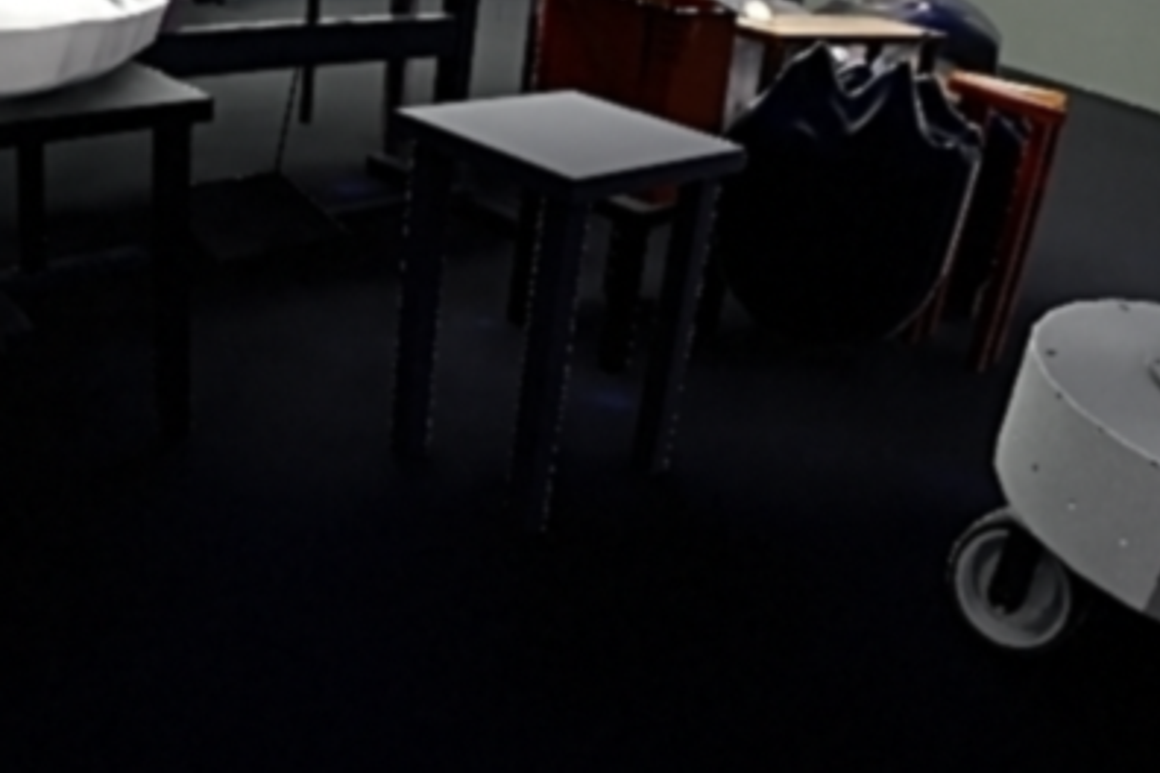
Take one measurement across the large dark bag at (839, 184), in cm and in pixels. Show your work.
Real size ≈ 48.3 cm
Edges: (792, 345), (874, 70)
Size in pixels = √((874 − 792)² + (345 − 70)²) = 287 px
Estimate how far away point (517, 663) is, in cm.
103.6
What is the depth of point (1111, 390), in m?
1.006
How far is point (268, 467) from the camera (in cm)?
129.8
